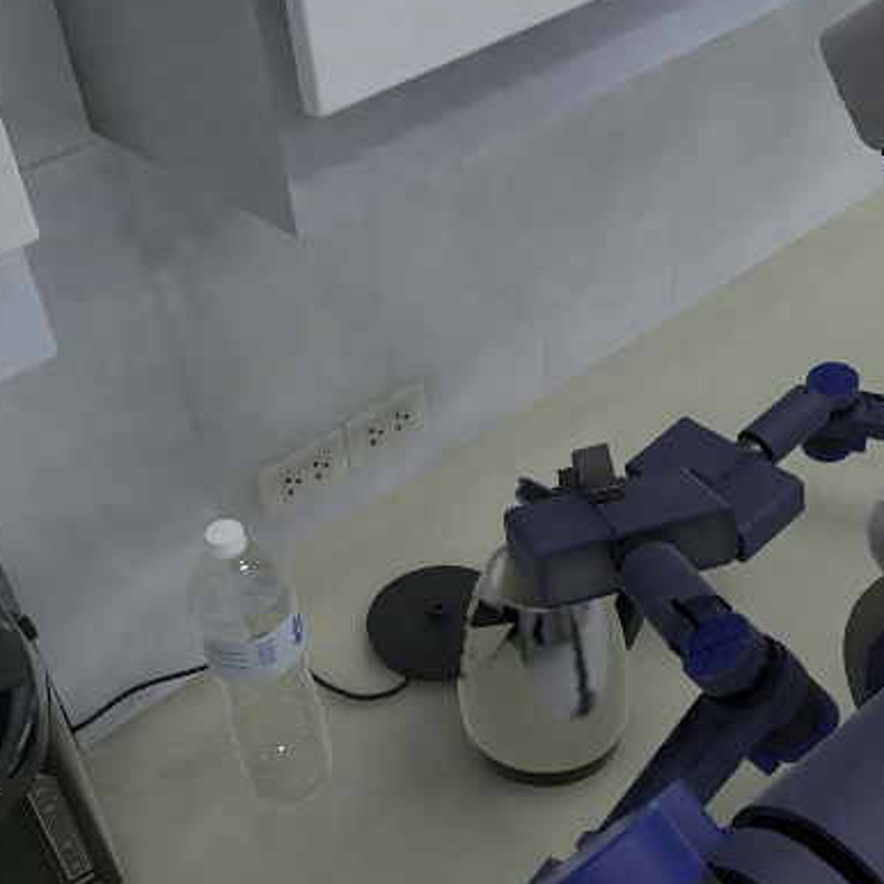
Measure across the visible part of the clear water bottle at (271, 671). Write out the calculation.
Actual size ≈ 7.7 cm
Edge pixels: (217, 684), (306, 663)
Size in the image = √((306 − 217)² + (684 − 663)²) = 91 px
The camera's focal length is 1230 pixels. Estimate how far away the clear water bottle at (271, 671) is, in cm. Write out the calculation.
Distance = focal length × actual size / size in the image = 1230 × 7.7 / 91 = 104.1 cm
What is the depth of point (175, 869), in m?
1.115
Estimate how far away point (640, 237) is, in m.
1.594
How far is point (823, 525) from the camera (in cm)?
136.3
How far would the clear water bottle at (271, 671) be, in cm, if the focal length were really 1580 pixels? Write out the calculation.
Distance = focal length × actual size / size in the image = 1580 × 7.7 / 91 = 133.7 cm
